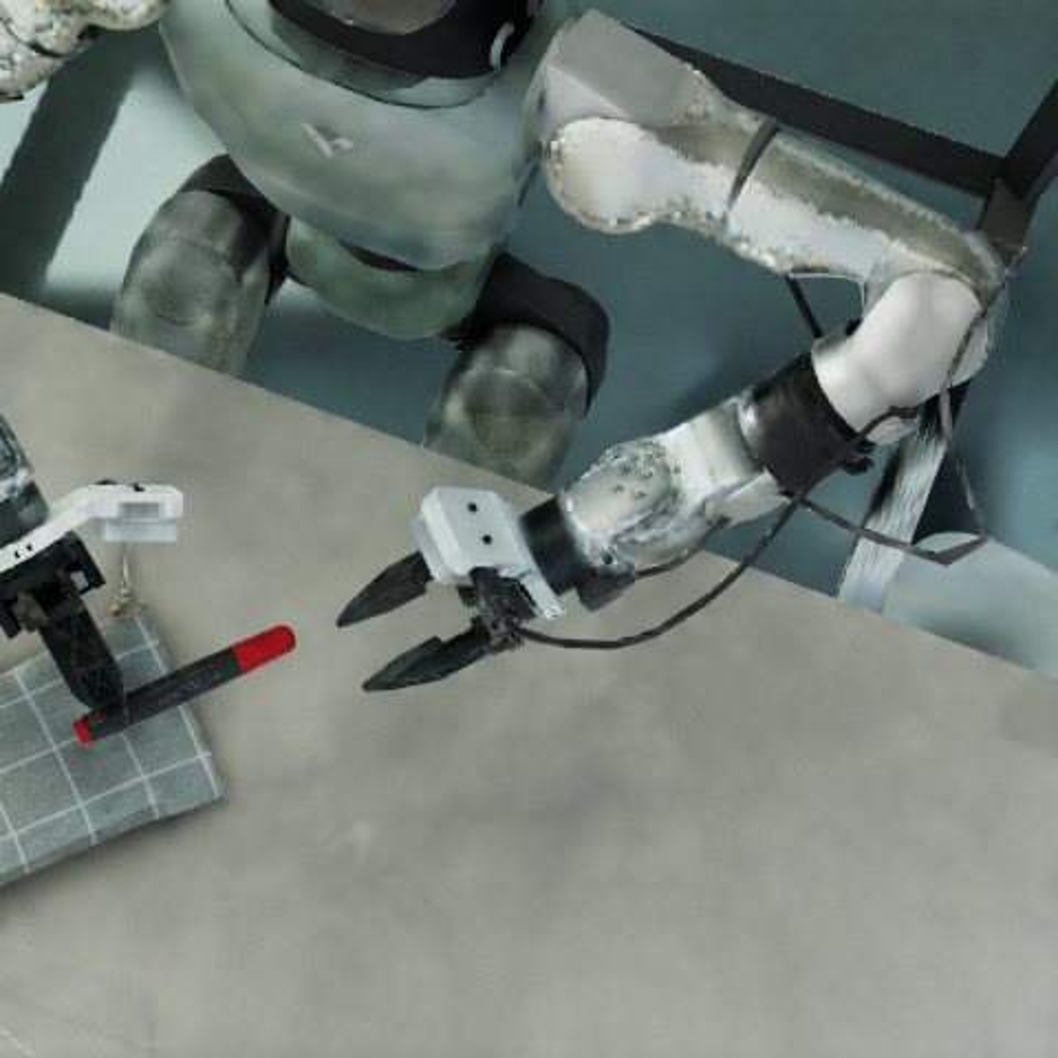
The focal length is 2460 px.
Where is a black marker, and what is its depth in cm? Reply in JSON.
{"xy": [150, 697], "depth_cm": 134.1}
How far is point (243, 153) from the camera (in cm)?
134.5
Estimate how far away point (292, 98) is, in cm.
126.6
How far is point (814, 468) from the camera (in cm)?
126.5
